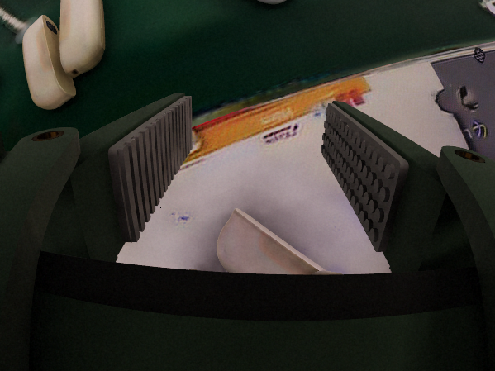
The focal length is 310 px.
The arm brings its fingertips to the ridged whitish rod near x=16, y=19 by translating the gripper two hundred ninety-six millimetres left, one hundred seven millimetres up and one hundred ninety-six millimetres forward.
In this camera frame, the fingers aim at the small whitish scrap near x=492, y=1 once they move up.
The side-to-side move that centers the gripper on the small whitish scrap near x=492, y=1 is two hundred ninety-nine millimetres right.
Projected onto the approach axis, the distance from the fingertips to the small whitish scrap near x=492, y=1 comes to two hundred fourteen millimetres.
